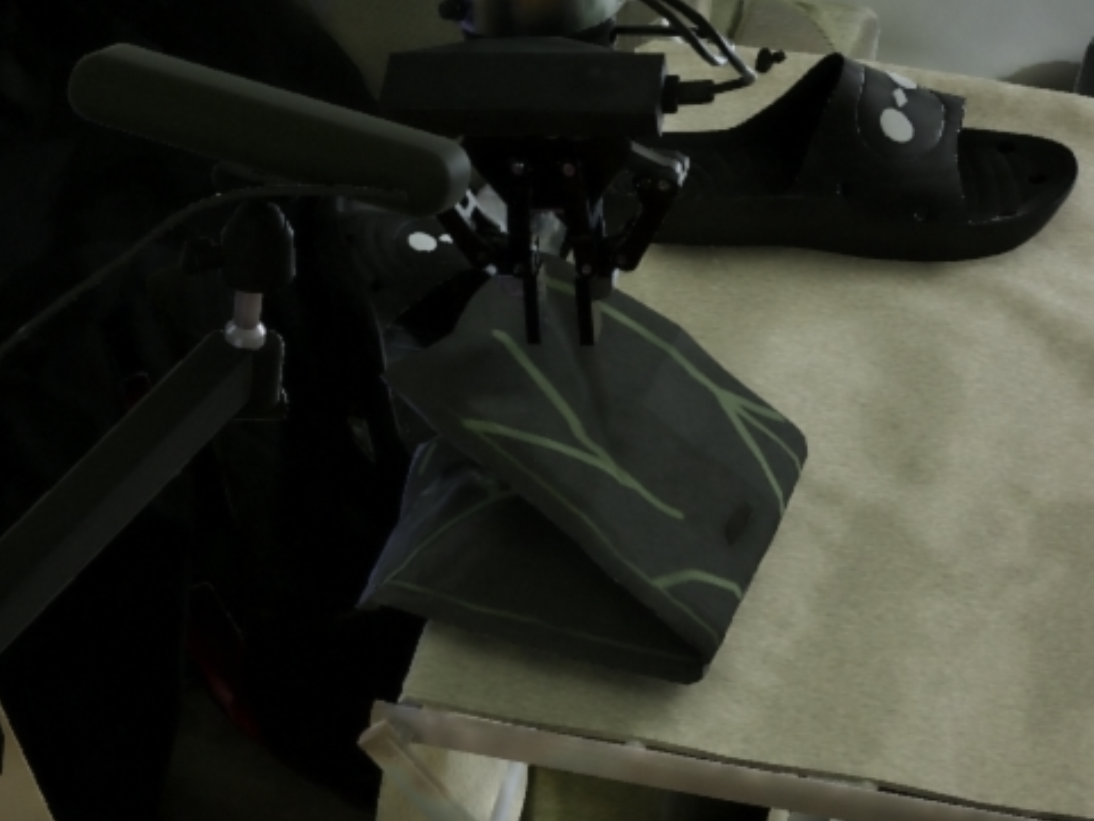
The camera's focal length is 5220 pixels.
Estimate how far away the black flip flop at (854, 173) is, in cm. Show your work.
Actual size ≈ 10.7 cm
Opposite edges: (849, 254), (862, 64)
Size in pixels = √((862 − 849)² + (254 − 64)²) = 190 px
Depth = focal length × actual size / size in pixels = 5220 × 10.7 / 190 = 294.0 cm
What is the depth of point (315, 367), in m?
3.660
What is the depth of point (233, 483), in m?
3.578
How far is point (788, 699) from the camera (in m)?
2.536
